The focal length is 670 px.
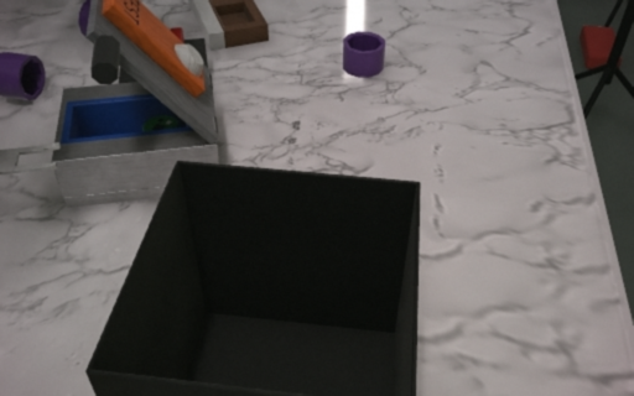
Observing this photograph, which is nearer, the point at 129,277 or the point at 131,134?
the point at 129,277

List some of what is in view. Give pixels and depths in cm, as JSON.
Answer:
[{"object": "cap", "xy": [364, 46], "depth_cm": 72.8}]

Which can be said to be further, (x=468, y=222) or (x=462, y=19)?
(x=462, y=19)

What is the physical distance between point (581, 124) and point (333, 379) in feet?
1.241

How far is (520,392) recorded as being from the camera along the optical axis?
1.444 ft

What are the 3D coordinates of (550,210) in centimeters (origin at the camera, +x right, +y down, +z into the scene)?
(19.8, 1.1, 56.5)

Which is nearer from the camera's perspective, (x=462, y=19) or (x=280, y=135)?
(x=280, y=135)

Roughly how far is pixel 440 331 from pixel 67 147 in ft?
1.071

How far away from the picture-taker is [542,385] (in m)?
0.444

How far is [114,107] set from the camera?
23.23 inches

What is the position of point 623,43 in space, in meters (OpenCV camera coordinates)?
(0.730, -0.367, 1.588)

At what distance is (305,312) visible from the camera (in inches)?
18.41

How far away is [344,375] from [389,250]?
9.6 centimetres

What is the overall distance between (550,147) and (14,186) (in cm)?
48.8

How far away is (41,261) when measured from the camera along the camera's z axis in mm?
520

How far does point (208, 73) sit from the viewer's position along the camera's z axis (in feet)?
1.986

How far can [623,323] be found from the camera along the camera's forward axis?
481mm

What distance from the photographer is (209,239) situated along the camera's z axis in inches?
16.82
